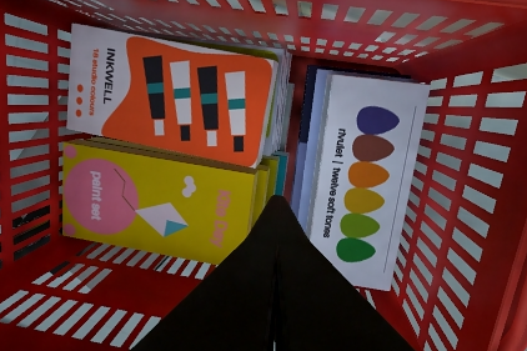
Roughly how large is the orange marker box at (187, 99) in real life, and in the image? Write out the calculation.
Actual size ≈ 21.7 cm
Endpoints: (68, 77), (269, 114)
Size in pixels = √((269 − 68)² + (114 − 77)²) = 204 px
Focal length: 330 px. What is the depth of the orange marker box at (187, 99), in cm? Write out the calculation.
Depth = focal length × actual size / size in pixels = 330 × 21.7 / 204 = 35.1 cm
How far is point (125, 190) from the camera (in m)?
0.359
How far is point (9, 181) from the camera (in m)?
0.315
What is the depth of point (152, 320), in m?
1.134
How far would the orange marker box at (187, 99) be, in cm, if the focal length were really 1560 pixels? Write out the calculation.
Depth = focal length × actual size / size in pixels = 1560 × 21.7 / 204 = 165.9 cm
